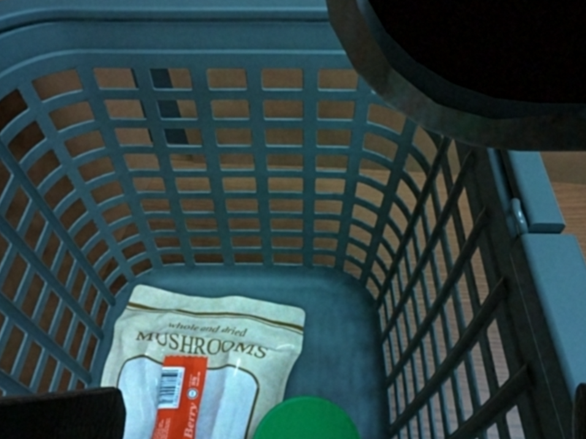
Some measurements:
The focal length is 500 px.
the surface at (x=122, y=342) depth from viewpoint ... 39 cm
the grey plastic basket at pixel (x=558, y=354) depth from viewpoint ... 16 cm
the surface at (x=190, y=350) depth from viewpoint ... 39 cm
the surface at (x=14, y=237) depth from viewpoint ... 30 cm
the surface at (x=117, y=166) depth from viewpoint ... 36 cm
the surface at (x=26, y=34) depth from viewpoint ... 29 cm
